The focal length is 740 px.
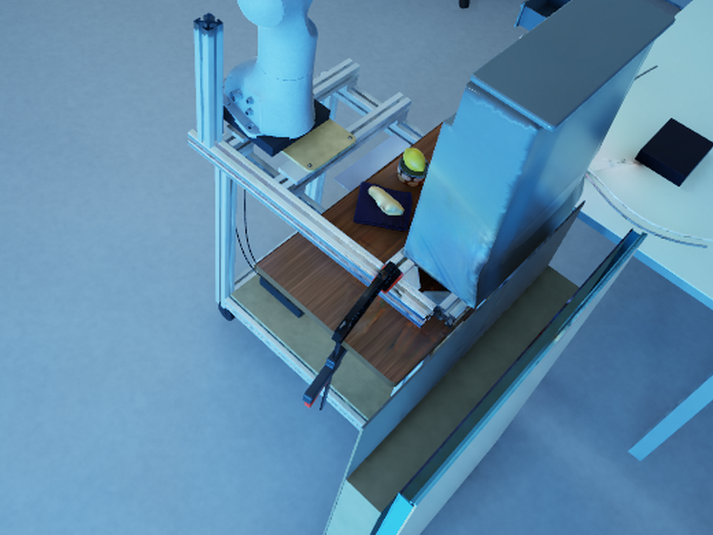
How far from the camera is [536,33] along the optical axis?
1.111 metres

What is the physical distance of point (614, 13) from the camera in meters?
1.172

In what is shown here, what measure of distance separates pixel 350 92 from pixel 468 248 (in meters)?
0.645

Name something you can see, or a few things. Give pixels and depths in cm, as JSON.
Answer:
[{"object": "washing machine", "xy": [551, 111], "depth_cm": 101.1}, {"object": "dark folded cloth", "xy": [364, 211], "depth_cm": 148.4}, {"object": "long thin panel", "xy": [412, 509], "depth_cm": 99.3}]

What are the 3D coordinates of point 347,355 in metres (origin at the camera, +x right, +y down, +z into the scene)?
(-0.024, 0.235, 1.993)

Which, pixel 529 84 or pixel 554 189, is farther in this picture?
pixel 554 189

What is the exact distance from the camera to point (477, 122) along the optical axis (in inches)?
41.96

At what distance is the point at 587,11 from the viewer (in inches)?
45.81

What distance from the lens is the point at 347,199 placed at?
151.1cm

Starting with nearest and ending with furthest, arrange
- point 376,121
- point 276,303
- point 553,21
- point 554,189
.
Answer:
point 553,21
point 554,189
point 376,121
point 276,303

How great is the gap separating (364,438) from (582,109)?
1.891 feet

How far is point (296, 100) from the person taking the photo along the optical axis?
1.423 m

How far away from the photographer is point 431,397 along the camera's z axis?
52.15 inches

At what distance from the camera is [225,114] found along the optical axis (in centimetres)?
150.0

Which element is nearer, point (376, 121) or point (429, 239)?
point (429, 239)

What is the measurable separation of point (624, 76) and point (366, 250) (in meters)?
0.555

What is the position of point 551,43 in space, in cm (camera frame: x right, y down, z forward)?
(29.2, -33.5, 110.2)

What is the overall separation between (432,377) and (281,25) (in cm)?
64.5
